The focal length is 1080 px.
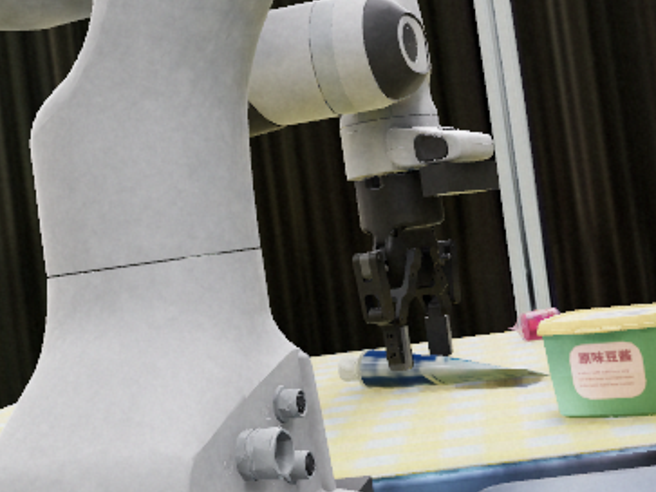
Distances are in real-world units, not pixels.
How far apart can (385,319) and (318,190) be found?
92.1 cm

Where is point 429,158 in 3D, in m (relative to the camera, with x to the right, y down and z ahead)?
(0.085, -0.074, 0.899)

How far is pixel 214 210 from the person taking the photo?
0.529m

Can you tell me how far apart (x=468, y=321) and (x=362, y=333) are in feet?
0.590

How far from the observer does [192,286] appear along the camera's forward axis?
518 millimetres

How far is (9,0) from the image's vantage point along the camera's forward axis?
566 mm

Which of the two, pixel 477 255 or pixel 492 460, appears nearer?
pixel 492 460

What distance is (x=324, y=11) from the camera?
2.769ft

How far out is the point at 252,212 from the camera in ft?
1.832

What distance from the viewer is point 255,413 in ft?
1.662

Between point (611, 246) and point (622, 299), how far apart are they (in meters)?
0.090

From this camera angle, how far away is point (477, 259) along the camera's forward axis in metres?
1.799

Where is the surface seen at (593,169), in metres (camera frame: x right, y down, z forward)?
(0.446, -0.129, 1.788)

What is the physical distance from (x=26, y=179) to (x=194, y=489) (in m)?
1.263

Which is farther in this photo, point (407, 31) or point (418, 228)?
point (418, 228)

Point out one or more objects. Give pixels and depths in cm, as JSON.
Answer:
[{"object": "toothpaste tube", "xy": [431, 366], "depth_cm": 93.4}, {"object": "green container", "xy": [611, 348], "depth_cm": 68.9}]

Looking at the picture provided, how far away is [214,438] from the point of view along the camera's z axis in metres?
0.469

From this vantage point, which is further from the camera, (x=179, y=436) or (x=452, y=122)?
(x=452, y=122)
